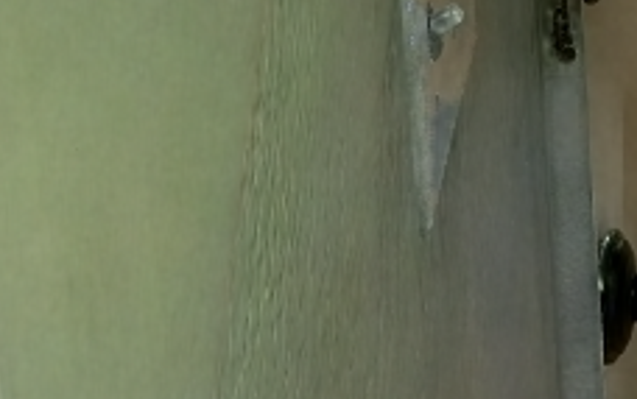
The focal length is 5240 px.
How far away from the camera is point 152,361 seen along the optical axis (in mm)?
1453

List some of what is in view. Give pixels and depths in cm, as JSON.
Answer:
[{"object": "door chain", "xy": [568, 48], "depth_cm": 220.7}]

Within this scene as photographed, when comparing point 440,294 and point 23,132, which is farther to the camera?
point 440,294

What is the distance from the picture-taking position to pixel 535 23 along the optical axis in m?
2.216

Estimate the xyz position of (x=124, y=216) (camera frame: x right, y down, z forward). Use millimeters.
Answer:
(-52, 5, 1410)

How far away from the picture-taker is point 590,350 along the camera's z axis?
7.662ft

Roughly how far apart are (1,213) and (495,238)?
86.1 centimetres

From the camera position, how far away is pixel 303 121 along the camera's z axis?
1.665 m

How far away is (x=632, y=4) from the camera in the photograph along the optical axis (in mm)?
2559

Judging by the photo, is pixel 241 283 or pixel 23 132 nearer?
pixel 23 132

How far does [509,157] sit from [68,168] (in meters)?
0.824

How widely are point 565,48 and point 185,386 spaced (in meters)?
0.732

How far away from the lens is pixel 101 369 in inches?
54.74

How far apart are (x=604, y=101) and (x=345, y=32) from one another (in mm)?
733

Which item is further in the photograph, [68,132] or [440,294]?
[440,294]

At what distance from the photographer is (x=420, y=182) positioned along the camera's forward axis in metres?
1.904

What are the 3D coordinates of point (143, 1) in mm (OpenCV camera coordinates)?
(-47, -54, 1423)

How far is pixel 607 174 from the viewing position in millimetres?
2481
